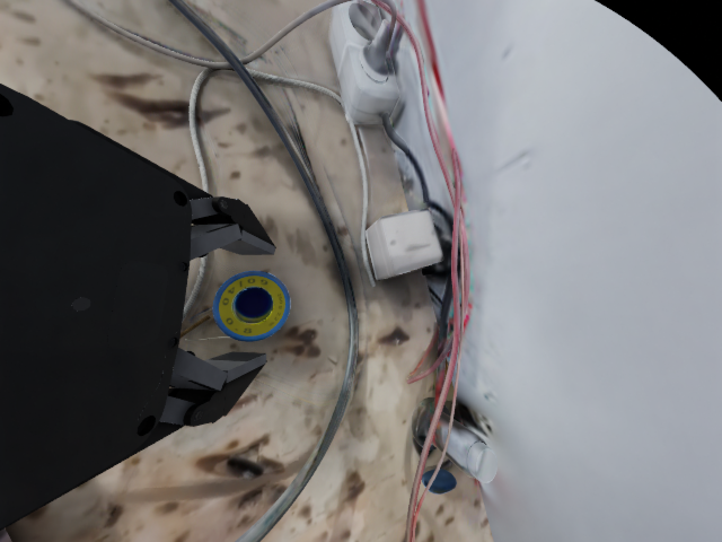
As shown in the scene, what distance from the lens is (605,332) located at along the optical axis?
11.7 centimetres

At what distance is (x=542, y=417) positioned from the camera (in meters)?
0.16

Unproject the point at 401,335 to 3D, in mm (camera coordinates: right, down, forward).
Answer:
(43, 69, 227)

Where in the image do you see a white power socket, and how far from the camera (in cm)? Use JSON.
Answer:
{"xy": [346, 35], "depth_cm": 20.5}

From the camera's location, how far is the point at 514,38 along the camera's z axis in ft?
0.42

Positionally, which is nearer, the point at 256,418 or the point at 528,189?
the point at 528,189

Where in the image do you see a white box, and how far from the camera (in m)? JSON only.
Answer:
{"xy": [410, 239], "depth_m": 0.200}

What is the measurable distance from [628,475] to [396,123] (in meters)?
0.33

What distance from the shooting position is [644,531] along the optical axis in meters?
0.12

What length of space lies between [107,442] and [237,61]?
10.34 inches

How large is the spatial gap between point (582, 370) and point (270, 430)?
227 millimetres

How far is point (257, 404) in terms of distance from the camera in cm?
17.6

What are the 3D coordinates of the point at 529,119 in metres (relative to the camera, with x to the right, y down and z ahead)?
(0.102, -0.092, 0.129)

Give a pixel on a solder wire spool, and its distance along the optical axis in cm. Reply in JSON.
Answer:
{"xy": [263, 308], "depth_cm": 15.1}

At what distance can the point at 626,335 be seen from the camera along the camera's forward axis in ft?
0.36

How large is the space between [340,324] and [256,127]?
8.15 inches

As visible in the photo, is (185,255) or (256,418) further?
(256,418)

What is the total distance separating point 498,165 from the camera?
150 mm

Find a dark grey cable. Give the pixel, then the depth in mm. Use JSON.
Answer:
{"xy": [254, 536], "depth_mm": 124}

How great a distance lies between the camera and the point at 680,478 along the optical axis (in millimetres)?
103
